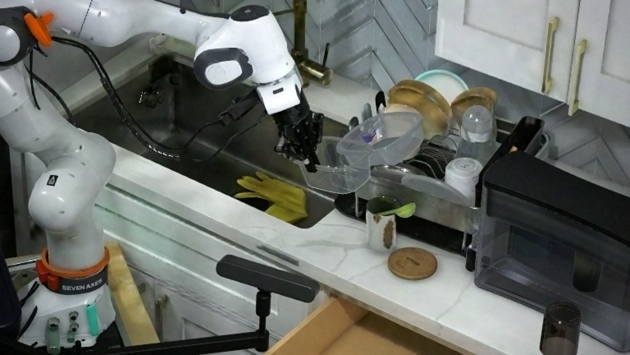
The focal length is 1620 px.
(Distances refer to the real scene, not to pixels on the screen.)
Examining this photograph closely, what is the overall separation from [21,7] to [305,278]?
0.728 meters

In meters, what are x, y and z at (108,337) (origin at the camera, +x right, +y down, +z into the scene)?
(-0.413, 0.319, 3.242)

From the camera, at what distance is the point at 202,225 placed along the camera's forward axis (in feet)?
11.153

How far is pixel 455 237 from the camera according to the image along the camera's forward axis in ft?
10.877

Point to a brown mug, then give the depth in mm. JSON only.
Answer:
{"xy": [555, 314], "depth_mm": 2992}

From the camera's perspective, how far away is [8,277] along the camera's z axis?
3151 mm

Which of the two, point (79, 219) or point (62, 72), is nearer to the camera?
point (79, 219)

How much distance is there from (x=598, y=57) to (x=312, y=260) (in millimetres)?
712

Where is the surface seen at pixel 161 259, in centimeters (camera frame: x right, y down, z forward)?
(-33.7, 17.9, 355.3)

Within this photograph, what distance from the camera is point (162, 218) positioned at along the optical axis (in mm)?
3487

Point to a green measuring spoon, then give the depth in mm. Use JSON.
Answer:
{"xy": [405, 213], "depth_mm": 3194}

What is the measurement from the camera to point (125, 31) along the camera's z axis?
297.1 cm

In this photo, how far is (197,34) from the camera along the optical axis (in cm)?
308.1

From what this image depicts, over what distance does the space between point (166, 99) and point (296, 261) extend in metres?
0.878

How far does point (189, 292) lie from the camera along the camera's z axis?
11.623 ft

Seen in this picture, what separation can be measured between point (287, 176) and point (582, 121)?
2.541 ft

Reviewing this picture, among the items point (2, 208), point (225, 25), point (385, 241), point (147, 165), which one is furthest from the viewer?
point (2, 208)

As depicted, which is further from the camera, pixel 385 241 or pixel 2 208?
pixel 2 208

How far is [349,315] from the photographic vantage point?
338.3 cm
